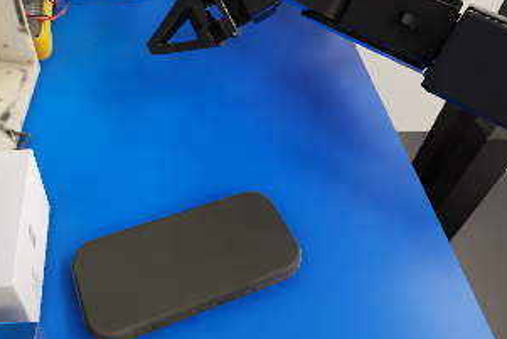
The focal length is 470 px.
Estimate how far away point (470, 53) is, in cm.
43.6
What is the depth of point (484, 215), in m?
1.162
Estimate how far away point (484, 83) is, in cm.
43.8
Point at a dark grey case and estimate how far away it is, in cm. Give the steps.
Pixel: (206, 274)
Edge pixels: (79, 302), (286, 222)
Apparent size = √((286 - 79)² + (302 - 222)²) = 222 px
Actual size ≈ 20.9 cm
Depth = focal length × actual size / apparent size = 470 × 20.9 / 222 = 44.2 cm
